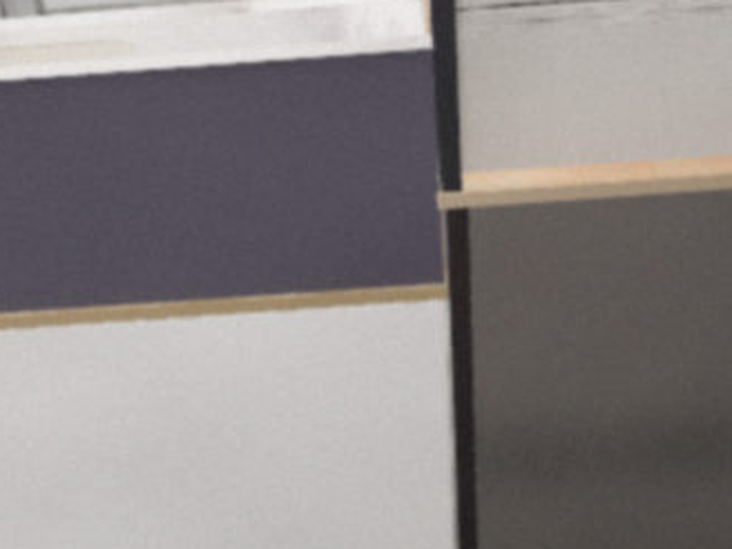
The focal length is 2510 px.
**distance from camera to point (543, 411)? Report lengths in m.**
1.45 metres

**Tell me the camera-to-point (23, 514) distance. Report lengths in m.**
1.51 metres

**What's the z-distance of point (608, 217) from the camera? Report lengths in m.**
1.31 metres

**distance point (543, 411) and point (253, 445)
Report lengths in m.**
0.17 metres

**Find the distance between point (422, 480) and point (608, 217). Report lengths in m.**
0.26 metres

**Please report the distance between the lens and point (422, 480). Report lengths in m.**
1.50 metres

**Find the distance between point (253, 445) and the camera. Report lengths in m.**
1.47 metres

